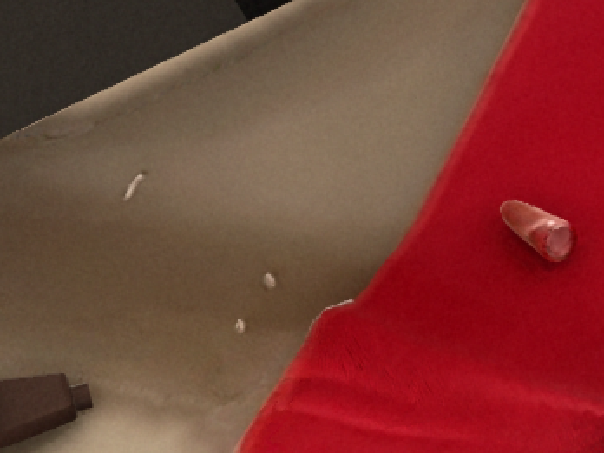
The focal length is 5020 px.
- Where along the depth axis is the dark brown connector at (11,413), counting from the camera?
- Around 147 cm.
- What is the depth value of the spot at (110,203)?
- Around 153 cm.
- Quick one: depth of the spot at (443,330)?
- Around 144 cm.
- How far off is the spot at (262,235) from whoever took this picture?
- Around 150 cm.
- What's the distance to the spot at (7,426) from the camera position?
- Around 147 cm.
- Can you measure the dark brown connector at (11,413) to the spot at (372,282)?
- Around 11 cm.
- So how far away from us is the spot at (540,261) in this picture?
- Around 144 cm.
